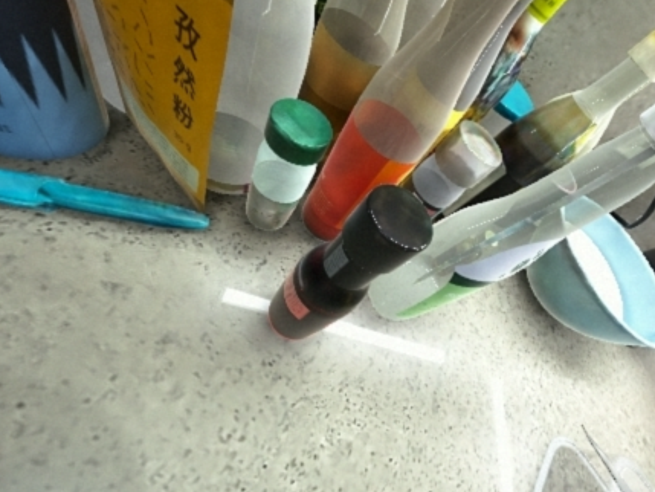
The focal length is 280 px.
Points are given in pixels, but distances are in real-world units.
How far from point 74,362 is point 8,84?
16.0 cm

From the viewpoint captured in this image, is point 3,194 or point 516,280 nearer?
point 3,194

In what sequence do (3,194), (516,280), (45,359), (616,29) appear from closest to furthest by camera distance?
1. (45,359)
2. (3,194)
3. (616,29)
4. (516,280)

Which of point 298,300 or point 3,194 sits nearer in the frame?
point 298,300

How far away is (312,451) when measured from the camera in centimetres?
20.4

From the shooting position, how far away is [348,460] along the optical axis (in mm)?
208

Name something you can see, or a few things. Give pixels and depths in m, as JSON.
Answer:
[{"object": "turquoise utensil", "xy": [194, 220], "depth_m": 0.243}, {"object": "spice jar", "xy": [280, 199], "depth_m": 0.225}, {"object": "light blue bowl", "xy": [651, 320], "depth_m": 0.324}, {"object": "clear spray bottle", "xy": [496, 236], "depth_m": 0.164}, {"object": "seasoning container", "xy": [435, 174], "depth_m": 0.245}]

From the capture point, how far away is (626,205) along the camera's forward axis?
1.404ft

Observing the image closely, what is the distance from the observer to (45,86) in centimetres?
19.8

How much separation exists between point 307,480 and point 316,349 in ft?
0.287

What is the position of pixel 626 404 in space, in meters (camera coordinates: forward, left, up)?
(0.347, -0.445, -0.234)

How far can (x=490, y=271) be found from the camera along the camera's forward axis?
17.3 cm

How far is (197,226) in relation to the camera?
0.244 meters

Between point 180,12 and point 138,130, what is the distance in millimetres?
153

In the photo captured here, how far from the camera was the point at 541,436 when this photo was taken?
10.80 inches

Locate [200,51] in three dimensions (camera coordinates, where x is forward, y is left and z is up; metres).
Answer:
(0.156, 0.058, 0.095)

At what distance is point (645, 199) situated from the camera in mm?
410

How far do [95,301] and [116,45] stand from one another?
0.539ft
